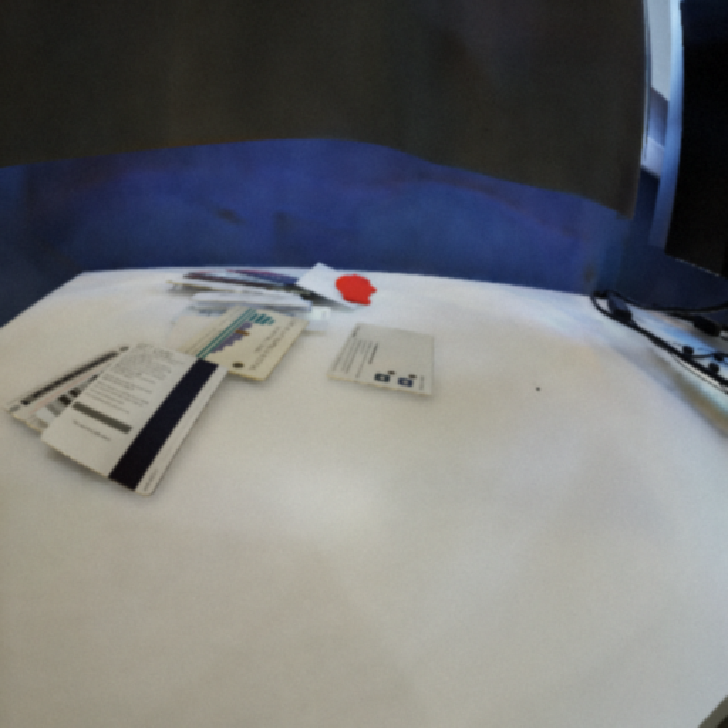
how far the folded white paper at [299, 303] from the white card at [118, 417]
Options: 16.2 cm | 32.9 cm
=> 16.2 cm
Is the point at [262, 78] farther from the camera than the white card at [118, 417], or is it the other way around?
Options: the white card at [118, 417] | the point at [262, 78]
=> the point at [262, 78]
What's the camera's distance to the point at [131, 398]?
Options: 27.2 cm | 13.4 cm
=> 13.4 cm
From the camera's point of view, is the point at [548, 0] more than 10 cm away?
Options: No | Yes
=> Yes
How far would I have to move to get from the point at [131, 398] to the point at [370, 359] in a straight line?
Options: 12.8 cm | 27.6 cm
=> 12.8 cm
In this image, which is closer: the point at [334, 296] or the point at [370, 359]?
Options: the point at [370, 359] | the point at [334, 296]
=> the point at [370, 359]
